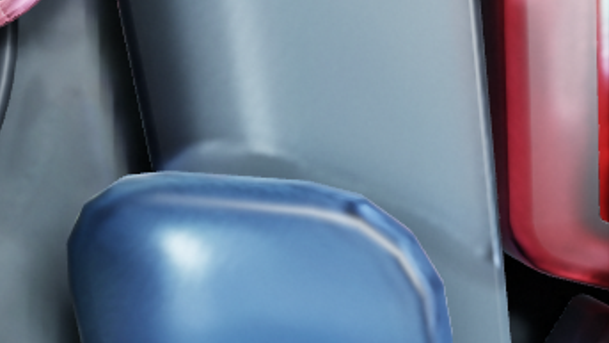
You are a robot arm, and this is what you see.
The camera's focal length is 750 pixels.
Prompt: How much depth separates point [283, 219] from point [86, 119] in m? Just the number.
Response: 0.033

Prompt: What's the straight distance from point [316, 43] over to point [537, 214] in m? Just the number.
Response: 0.045

Prompt: What distance separates point [458, 57] from point [86, 119] in m? Just the number.
Response: 0.069

Prompt: how far away is point [309, 6] from point [393, 281]
Give it in m. Just the number.
Response: 0.046

Prompt: How far from the camera would you say point [393, 281] is in m? Just the number.
Response: 0.109

